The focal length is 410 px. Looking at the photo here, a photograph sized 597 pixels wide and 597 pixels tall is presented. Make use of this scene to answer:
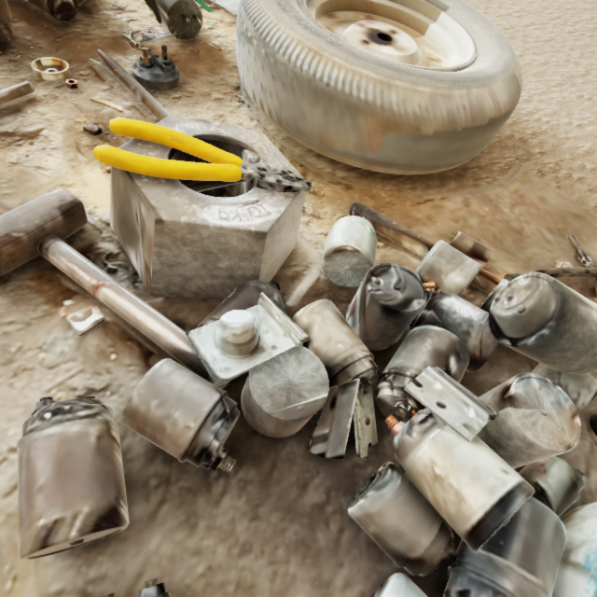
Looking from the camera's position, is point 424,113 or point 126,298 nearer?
point 126,298

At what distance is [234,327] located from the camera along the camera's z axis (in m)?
0.29

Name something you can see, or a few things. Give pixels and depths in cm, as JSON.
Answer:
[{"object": "hammer", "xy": [30, 220], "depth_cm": 35.5}, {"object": "dark grey metal cylinder", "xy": [374, 318], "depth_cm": 35.4}]

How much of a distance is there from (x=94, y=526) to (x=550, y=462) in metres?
0.34

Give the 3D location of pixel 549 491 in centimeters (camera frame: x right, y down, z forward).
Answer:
(19.3, 14.8, 31.1)

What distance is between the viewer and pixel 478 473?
0.25 m

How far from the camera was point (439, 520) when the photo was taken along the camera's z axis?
0.27 meters

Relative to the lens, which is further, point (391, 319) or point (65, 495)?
point (391, 319)

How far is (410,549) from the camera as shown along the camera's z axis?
10.42 inches

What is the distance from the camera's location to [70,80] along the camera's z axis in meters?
0.54

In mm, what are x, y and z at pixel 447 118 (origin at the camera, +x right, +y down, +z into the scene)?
(176, -214, 480)

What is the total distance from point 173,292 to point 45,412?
0.15 meters

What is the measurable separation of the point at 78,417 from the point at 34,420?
0.03 metres

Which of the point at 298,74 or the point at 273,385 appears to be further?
the point at 298,74

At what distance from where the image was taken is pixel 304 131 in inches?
20.49

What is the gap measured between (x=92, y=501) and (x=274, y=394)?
12.6 centimetres

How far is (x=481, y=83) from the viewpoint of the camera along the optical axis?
49.4 centimetres

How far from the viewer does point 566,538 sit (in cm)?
29.6
